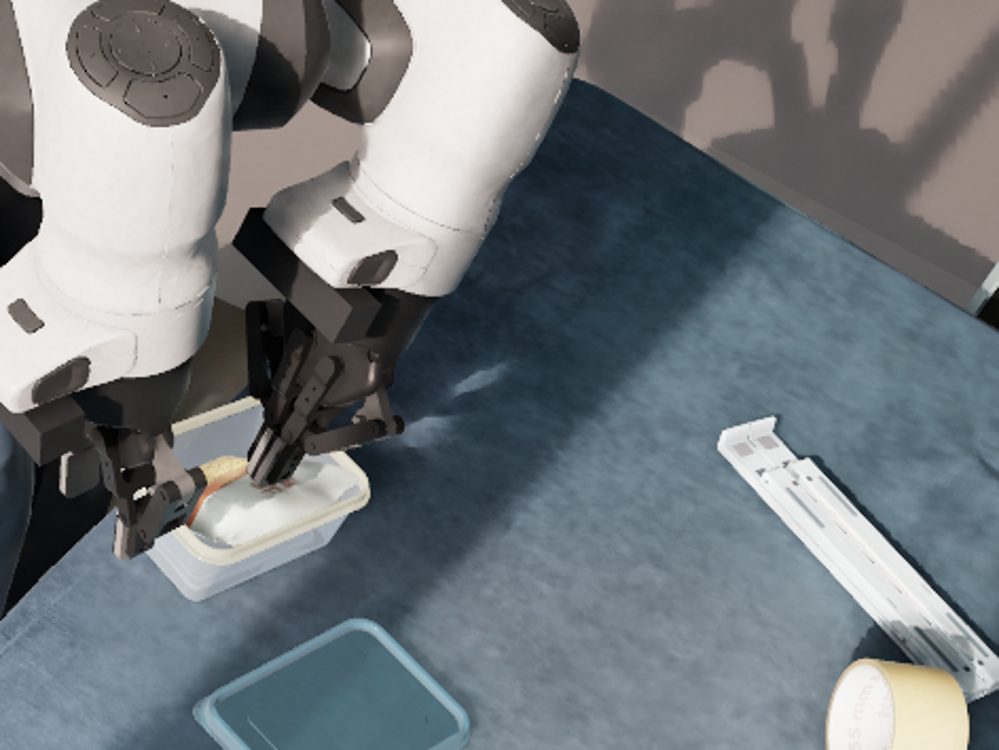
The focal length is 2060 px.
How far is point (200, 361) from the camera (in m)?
2.57
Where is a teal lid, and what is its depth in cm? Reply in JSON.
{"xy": [371, 725], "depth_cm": 124.3}
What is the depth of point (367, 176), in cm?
114.0
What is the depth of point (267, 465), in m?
1.25
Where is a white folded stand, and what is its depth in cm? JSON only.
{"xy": [885, 577], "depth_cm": 151.1}
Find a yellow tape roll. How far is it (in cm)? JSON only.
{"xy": [898, 719], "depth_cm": 130.4}
